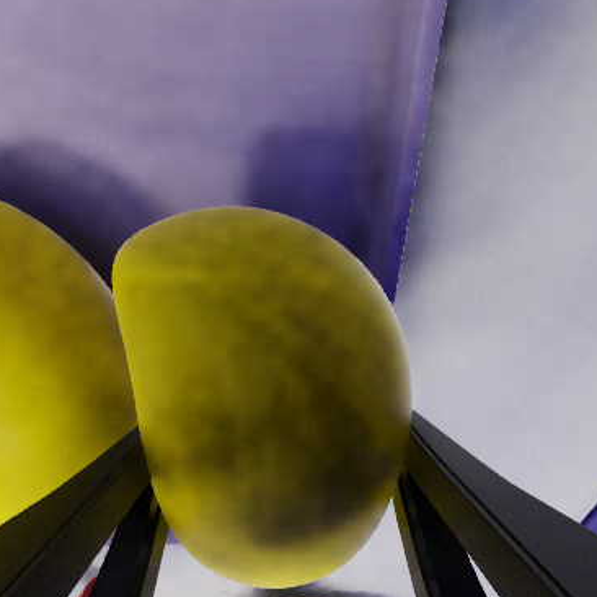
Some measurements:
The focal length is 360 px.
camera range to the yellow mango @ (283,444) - 5.9 centimeters
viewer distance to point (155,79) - 7.9 centimeters
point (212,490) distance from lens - 6.6 centimeters
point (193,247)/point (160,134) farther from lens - Point (160,134)
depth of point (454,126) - 9.4 centimeters
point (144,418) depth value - 6.7 centimeters
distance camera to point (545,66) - 8.7 centimeters
